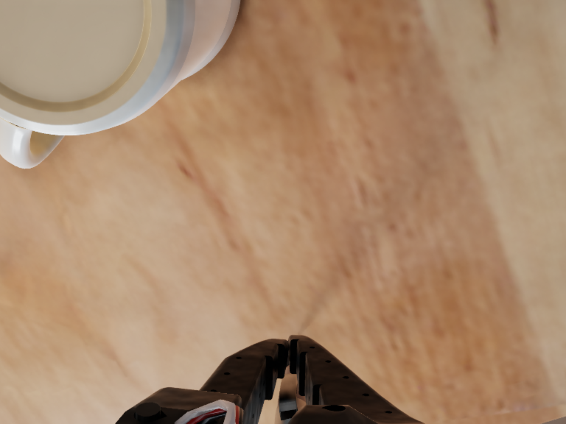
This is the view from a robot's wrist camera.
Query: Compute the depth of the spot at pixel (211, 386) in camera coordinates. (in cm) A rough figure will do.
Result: That's 16 cm.
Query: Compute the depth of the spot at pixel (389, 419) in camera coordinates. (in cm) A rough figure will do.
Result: That's 14 cm.
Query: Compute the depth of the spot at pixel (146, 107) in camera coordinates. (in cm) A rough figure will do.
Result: That's 17 cm.
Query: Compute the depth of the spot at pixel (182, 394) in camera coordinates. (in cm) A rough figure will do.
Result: That's 13 cm.
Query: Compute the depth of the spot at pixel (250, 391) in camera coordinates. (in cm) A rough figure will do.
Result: That's 16 cm.
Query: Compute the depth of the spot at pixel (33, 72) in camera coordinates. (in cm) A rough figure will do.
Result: That's 16 cm.
